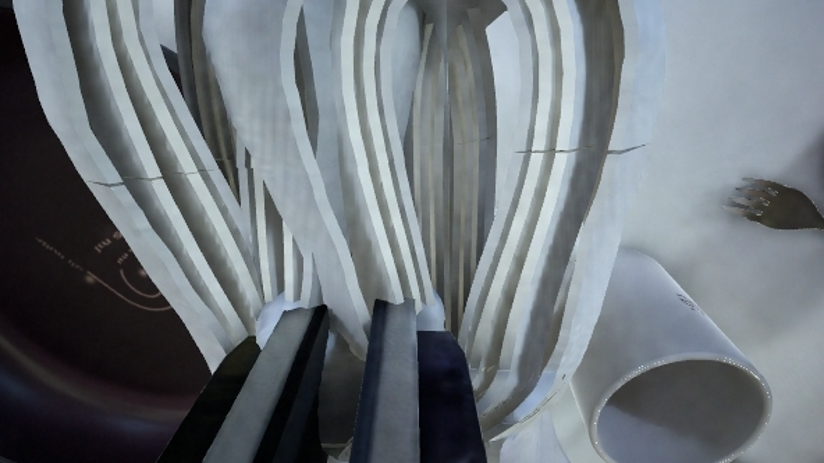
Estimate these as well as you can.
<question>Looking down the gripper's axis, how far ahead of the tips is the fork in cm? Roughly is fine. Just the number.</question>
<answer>19</answer>
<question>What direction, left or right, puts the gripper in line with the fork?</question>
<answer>right</answer>
